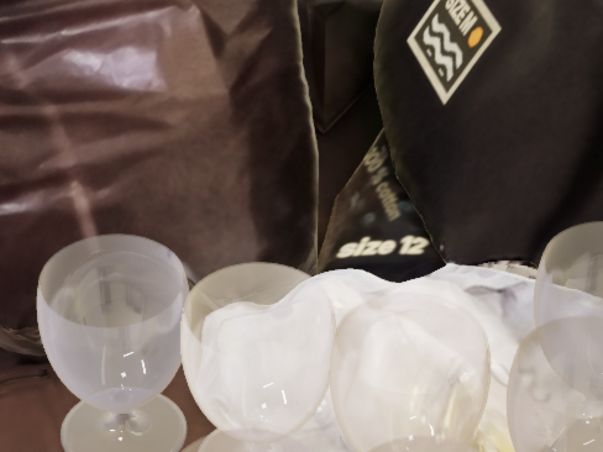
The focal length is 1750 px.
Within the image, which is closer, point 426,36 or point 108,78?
point 108,78

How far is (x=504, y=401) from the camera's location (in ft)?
2.827

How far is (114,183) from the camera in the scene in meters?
0.894

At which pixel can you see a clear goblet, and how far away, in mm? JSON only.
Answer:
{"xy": [101, 332], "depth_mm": 829}

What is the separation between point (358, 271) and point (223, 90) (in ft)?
0.410

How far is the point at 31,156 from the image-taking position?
891 mm

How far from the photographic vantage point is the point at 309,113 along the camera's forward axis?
950 mm

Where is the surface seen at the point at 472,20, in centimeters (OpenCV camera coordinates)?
(9.9, -11.9, 101.5)

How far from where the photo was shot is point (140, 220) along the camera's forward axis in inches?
35.43

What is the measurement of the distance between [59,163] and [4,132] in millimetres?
33

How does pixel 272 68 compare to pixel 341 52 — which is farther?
pixel 341 52

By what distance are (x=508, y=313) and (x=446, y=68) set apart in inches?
6.46

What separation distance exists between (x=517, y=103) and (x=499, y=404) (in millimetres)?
181

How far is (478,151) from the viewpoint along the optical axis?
973 millimetres

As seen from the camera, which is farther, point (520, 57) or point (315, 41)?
point (315, 41)

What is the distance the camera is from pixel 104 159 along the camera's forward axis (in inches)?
35.19

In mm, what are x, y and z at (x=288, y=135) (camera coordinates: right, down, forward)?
(-7, -49, 943)

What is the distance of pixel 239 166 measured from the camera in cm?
93.7
